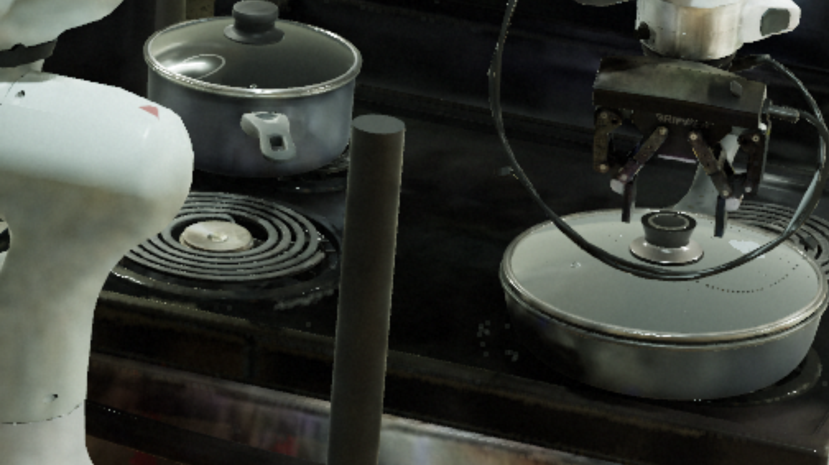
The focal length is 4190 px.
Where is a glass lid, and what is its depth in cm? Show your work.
Pixel: (242, 38)
Edges: (143, 48), (356, 48)
Apparent size = 356 - 143 = 213 px
True size: about 19.3 cm
Depth = focal length * true size / apparent size = 4190 * 19.3 / 213 = 379.7 cm
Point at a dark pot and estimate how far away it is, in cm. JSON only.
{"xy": [298, 145], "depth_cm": 370.6}
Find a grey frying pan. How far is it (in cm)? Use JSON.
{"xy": [693, 367], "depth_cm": 331.9}
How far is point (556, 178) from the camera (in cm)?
381.6
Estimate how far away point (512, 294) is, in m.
3.381
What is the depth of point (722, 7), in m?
3.277
